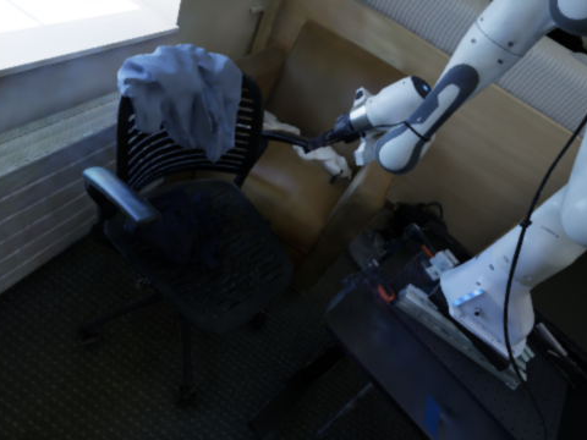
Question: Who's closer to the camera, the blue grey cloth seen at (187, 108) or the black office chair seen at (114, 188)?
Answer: The black office chair is closest.

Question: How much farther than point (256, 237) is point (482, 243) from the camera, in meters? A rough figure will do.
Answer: About 0.8 m.

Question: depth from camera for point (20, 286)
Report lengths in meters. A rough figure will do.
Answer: 1.2 m.

